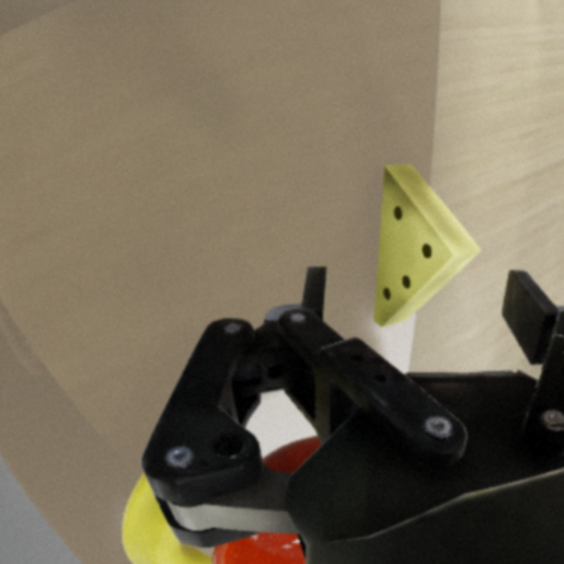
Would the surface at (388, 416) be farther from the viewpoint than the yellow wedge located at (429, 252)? No
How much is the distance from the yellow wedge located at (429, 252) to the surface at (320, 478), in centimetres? Around 14.1 cm, point to point.
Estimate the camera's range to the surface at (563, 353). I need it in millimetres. Depth: 88 mm.
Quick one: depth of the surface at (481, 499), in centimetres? I'd say 4.1 cm.
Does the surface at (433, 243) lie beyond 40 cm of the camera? No
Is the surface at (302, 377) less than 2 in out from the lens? No
